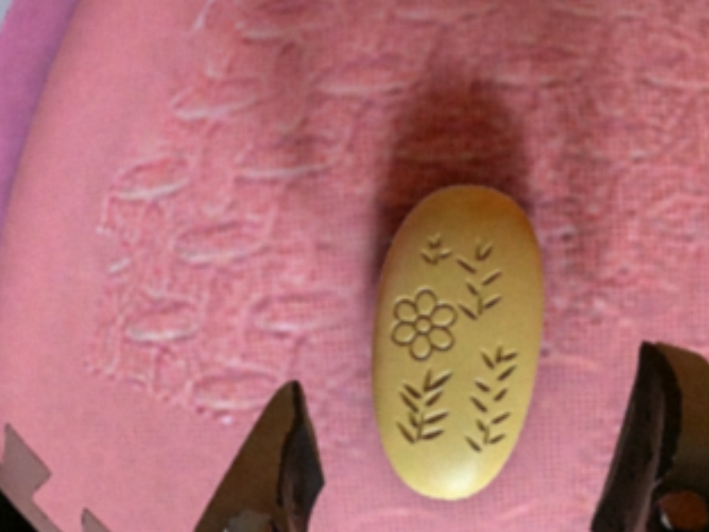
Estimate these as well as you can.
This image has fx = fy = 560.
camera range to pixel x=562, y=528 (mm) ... 144
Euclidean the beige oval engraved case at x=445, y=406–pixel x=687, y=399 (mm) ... 62
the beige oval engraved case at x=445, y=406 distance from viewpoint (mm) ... 126
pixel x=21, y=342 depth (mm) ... 184
